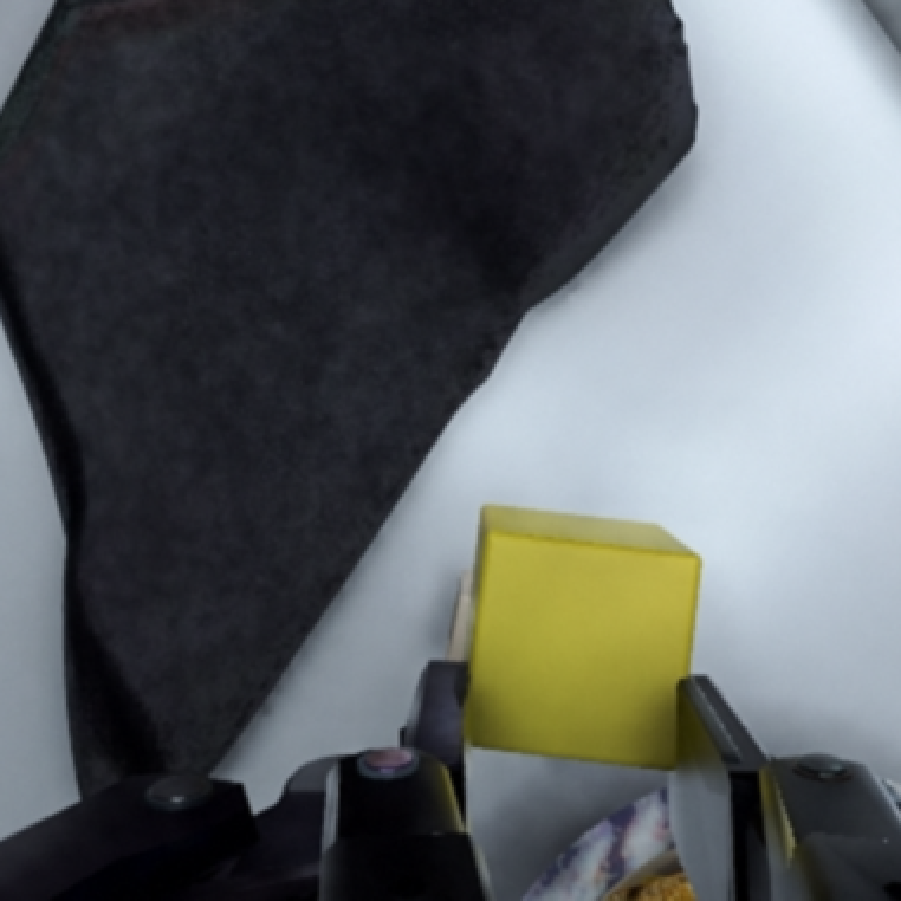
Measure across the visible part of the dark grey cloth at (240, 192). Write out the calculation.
Physical span ≈ 14.9 cm
Endpoints: (38, 37), (484, 380)
Span in pixels = √((484 − 38)² + (380 − 37)²) = 563 px
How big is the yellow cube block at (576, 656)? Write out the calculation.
Physical span ≈ 3.5 cm
Endpoints: (564, 759), (593, 515)
Span in pixels = √((593 − 564)² + (759 − 515)²) = 246 px
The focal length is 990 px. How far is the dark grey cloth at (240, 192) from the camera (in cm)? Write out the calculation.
Distance from the camera = focal length × physical span / span in pixels = 990 × 14.9 / 563 = 26.2 cm
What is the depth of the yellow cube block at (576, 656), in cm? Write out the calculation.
Distance from the camera = focal length × physical span / span in pixels = 990 × 3.5 / 246 = 14.1 cm
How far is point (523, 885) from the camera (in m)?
0.264
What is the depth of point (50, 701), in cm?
26.9
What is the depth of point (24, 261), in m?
0.263
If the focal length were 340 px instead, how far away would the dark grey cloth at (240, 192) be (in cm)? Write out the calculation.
Distance from the camera = focal length × physical span / span in pixels = 340 × 14.9 / 563 = 9.0 cm
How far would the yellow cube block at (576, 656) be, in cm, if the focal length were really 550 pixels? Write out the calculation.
Distance from the camera = focal length × physical span / span in pixels = 550 × 3.5 / 246 = 7.8 cm
